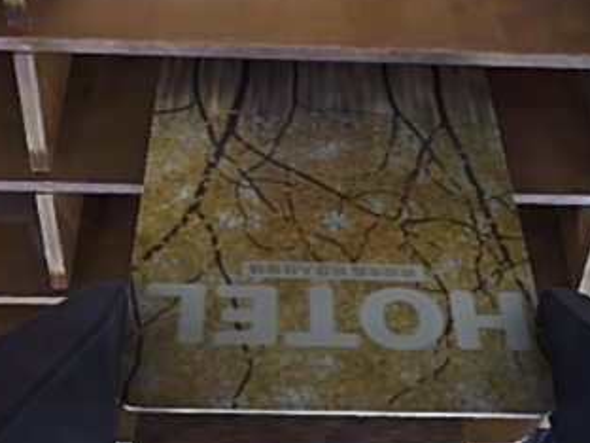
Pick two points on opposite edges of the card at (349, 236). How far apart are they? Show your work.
Real size ≈ 5.4 cm
Opposite edges: (136, 233), (523, 239)
Apparent size = √((523 − 136)² + (239 − 233)²) = 387 px
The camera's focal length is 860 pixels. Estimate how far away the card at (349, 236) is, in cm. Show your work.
Depth = focal length × real size / apparent size = 860 × 5.4 / 387 = 12.0 cm
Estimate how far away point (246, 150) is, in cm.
12.8
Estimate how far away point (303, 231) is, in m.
0.119
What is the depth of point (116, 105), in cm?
15.3
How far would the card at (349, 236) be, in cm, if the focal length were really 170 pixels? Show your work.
Depth = focal length × real size / apparent size = 170 × 5.4 / 387 = 2.4 cm
